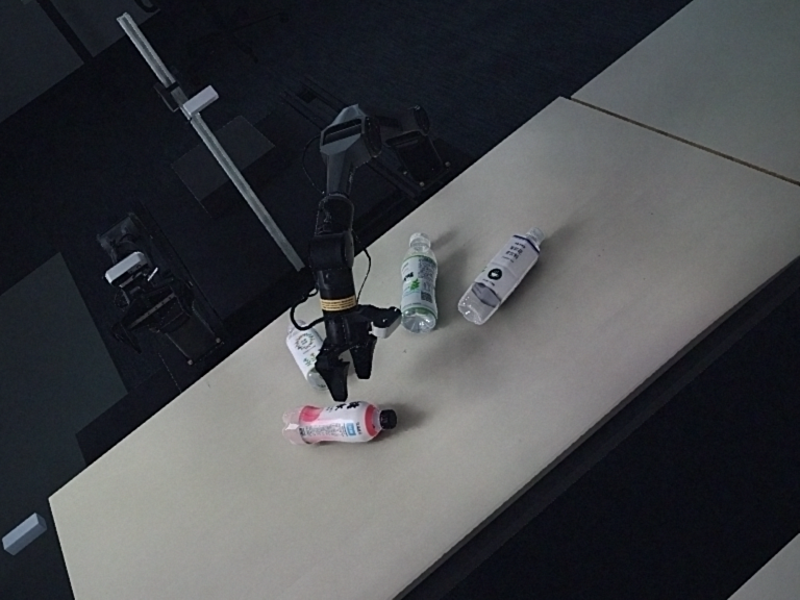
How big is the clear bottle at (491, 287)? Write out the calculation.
Real span ≈ 19.9 cm
Endpoints: (466, 318), (535, 234)
Apparent span = sqrt((535 - 466)^2 + (318 - 234)^2) = 109 px
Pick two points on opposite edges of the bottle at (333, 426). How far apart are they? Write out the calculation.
Real span ≈ 5.6 cm
Endpoints: (332, 406), (334, 440)
Apparent span = sqrt((334 - 332)^2 + (440 - 406)^2) = 34 px
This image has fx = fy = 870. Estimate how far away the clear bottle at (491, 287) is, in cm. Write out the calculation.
Depth = focal length * real span / apparent span = 870 * 19.9 / 109 = 158.8 cm
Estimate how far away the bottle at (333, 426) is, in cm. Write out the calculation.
Depth = focal length * real span / apparent span = 870 * 5.6 / 34 = 143.3 cm
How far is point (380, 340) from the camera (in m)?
1.605
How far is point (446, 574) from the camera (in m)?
1.229
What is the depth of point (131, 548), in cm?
151.4
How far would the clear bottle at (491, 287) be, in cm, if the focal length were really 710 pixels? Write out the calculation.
Depth = focal length * real span / apparent span = 710 * 19.9 / 109 = 129.6 cm
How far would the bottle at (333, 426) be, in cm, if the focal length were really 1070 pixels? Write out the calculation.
Depth = focal length * real span / apparent span = 1070 * 5.6 / 34 = 176.2 cm
